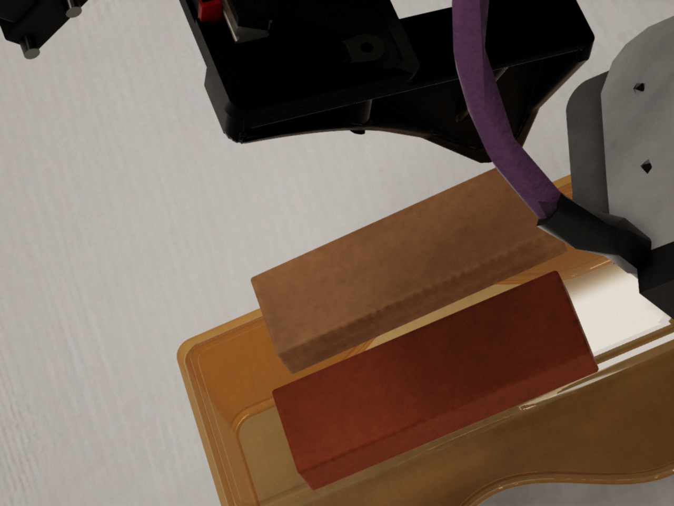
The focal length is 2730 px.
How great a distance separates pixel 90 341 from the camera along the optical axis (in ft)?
3.04

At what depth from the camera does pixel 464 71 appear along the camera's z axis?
54.2 centimetres

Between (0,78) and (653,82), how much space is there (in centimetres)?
45.2

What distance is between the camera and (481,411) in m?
0.78

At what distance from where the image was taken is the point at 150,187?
0.95m

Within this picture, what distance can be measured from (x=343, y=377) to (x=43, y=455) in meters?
0.16

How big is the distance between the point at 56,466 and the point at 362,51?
10.47 inches

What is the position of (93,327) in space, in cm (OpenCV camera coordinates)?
(-8.3, 2.5, 92.9)

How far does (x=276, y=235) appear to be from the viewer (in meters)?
0.92

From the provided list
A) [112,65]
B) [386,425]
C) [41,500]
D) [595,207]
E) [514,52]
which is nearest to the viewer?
[595,207]

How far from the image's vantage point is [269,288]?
814 mm

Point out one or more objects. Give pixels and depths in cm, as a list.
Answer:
- long red brown block (532,331): 78.0 cm
- light brown wood block (468,241): 80.1 cm

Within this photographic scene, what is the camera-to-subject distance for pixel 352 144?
0.93m

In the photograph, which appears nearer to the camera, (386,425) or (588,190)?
(588,190)

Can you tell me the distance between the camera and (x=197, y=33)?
695mm

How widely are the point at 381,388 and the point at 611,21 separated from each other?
19.7 cm

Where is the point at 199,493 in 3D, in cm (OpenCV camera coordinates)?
(-4.5, 7.8, 88.6)

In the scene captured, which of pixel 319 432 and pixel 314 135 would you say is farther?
pixel 314 135
